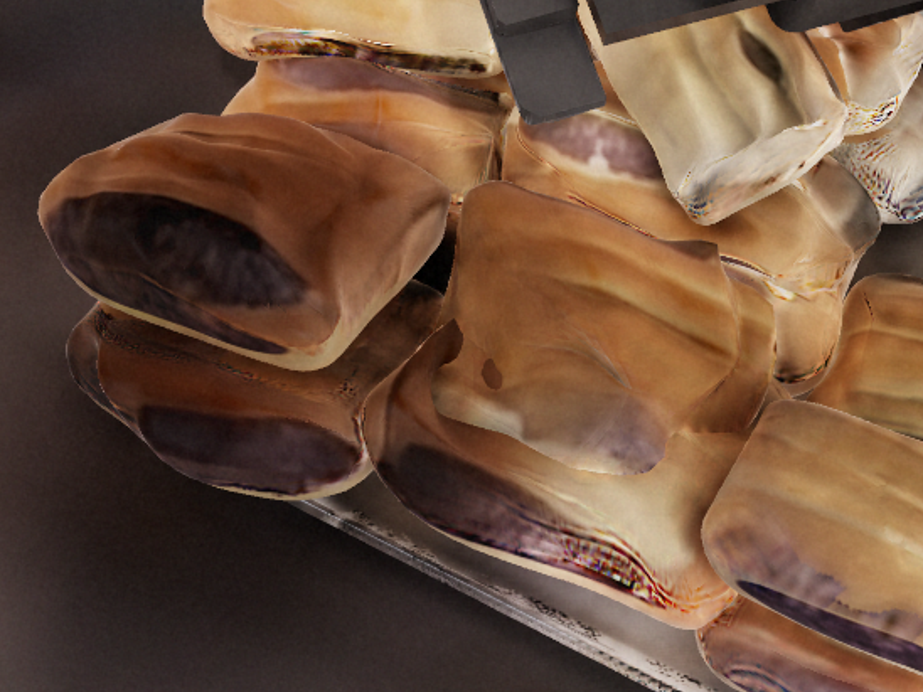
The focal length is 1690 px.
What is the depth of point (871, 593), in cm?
43.9
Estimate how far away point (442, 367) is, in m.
0.513
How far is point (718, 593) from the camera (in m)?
0.475
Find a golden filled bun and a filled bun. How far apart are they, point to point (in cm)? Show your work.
Golden filled bun: pixel (544, 310), depth ≈ 49.8 cm
Filled bun: pixel (480, 489), depth ≈ 48.4 cm
Difference in the image plane ≈ 5.4 cm
Depth difference = 49.8 - 48.4 = 1.4 cm
Total distance = sqrt(difference in the image plane^2 + depth difference^2) = sqrt(5.4^2 + 1.4^2) = 5.6 cm
